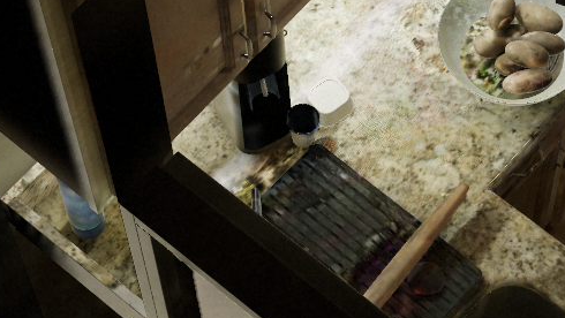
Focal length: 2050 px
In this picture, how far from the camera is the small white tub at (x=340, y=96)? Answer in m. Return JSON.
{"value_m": 3.96}
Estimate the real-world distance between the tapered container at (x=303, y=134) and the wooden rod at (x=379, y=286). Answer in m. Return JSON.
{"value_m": 0.33}
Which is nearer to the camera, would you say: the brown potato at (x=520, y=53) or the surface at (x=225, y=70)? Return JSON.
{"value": "surface at (x=225, y=70)"}
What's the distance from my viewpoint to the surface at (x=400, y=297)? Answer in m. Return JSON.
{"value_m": 3.80}
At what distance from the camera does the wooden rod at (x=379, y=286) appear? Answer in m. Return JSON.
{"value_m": 3.77}
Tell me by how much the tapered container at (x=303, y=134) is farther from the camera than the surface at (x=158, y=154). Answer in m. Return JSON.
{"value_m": 1.06}
